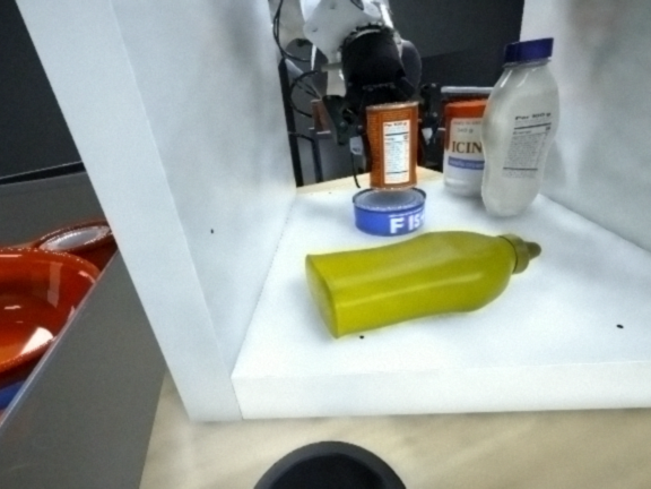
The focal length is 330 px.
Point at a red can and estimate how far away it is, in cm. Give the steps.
Location: (401, 133)
Edges: (392, 103), (395, 191)
Apparent size = √((395 - 392)² + (191 - 103)²) = 88 px
True size ≈ 8.8 cm
Depth = focal length · true size / apparent size = 330 · 8.8 / 88 = 33.0 cm
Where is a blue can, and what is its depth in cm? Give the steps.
Location: (409, 205)
Edges: (354, 212), (424, 211)
Apparent size = √((424 - 354)² + (212 - 211)²) = 70 px
True size ≈ 7.9 cm
Depth = focal length · true size / apparent size = 330 · 7.9 / 70 = 37.2 cm
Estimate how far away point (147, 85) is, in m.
0.142
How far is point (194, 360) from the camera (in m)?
0.200
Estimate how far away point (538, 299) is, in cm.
24.0
